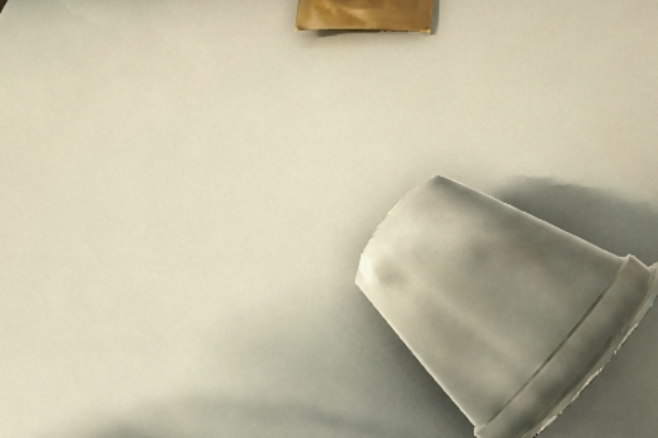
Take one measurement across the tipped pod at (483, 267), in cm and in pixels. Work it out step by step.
Physical size: about 4.5 cm
Edge pixels: (408, 192), (594, 378)
Apparent size = sqrt((594 - 408)^2 + (378 - 192)^2) = 263 px
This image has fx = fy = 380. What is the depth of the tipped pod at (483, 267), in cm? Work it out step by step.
Distance = focal length * physical size / apparent size = 380 * 4.5 / 263 = 6.5 cm
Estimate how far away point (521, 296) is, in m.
0.064
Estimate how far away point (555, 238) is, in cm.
7.0
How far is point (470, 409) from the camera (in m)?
0.071
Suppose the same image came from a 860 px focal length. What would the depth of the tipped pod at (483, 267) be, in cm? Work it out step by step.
Distance = focal length * physical size / apparent size = 860 * 4.5 / 263 = 14.7 cm
